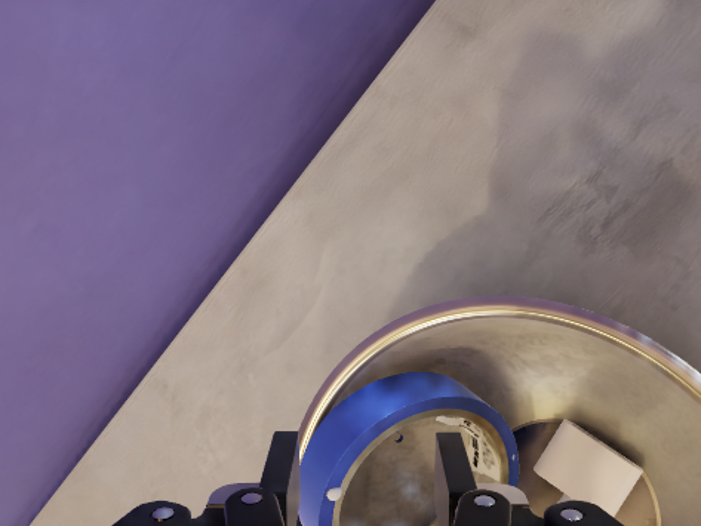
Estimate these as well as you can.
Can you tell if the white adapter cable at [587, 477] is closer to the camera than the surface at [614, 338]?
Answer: No
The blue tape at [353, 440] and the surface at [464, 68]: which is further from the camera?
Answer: The surface at [464, 68]
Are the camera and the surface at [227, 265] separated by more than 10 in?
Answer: Yes
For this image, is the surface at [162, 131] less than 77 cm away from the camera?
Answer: Yes
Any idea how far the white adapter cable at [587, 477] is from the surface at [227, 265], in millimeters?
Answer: 246 mm
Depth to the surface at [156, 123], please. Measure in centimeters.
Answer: 31.9 cm
